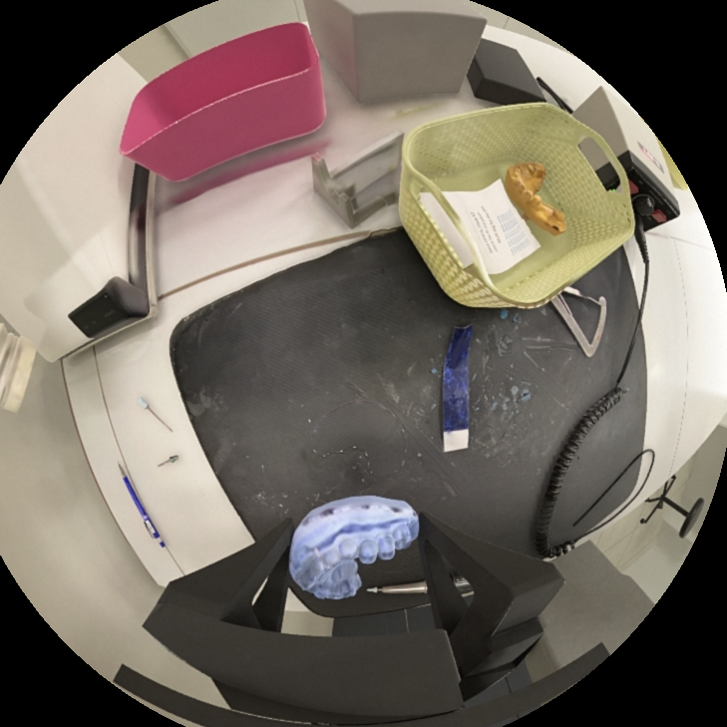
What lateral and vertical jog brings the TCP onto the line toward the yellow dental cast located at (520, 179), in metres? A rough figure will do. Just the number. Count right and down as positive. 0.13, -0.22
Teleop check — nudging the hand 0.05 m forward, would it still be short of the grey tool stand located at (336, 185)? Yes.
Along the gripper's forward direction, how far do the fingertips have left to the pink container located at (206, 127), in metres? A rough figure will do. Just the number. 0.05
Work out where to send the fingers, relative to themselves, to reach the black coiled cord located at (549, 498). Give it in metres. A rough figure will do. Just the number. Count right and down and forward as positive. 0.20, 0.07, 0.07
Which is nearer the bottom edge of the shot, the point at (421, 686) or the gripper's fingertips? The point at (421, 686).
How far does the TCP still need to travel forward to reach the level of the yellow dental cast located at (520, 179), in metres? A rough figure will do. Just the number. 0.06
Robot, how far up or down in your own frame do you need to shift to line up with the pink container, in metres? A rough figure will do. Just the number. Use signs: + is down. -0.26
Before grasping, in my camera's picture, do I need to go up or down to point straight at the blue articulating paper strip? up
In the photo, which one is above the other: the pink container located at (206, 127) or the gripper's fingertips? The pink container located at (206, 127).
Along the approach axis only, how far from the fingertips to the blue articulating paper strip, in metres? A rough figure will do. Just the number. 0.09
